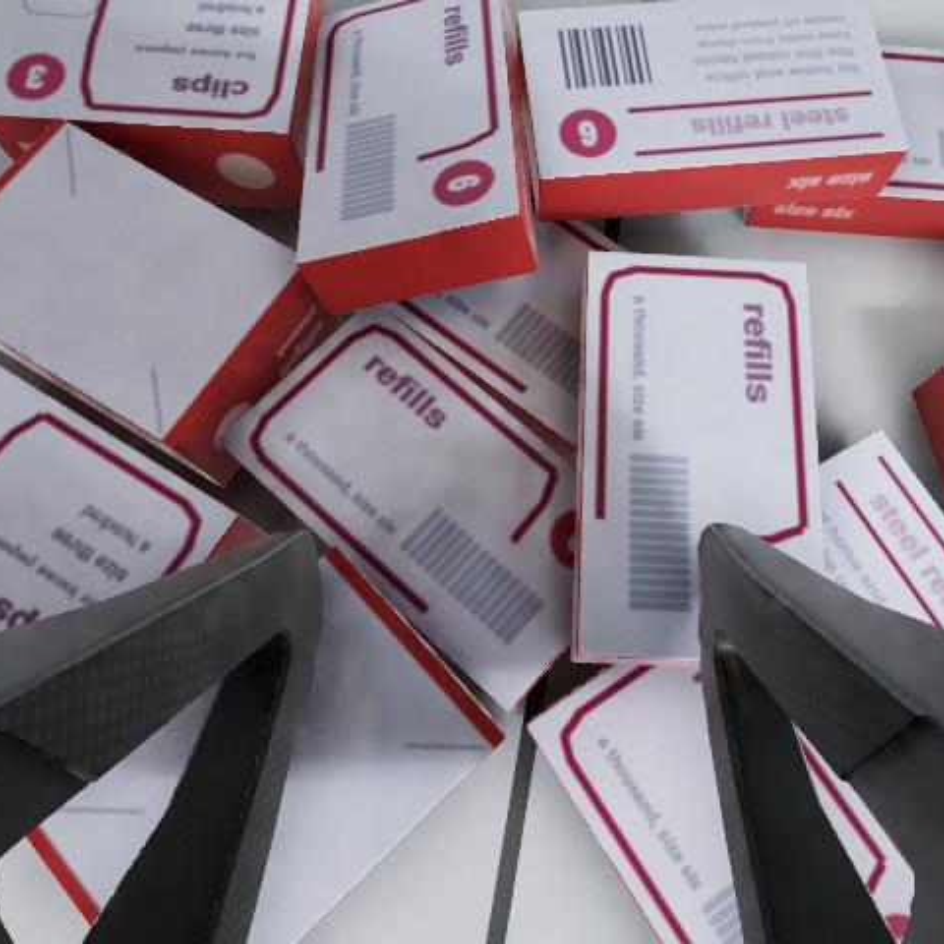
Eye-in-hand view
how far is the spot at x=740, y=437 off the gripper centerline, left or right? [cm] 3.5 cm to the right.
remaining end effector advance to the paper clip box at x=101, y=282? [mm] 39 mm.
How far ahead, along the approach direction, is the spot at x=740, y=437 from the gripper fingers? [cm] 2.1 cm.
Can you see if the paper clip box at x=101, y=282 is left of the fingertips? Yes.
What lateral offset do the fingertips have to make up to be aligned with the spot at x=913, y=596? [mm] 64 mm to the right.
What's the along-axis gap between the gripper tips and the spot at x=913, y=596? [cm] 1.4 cm.
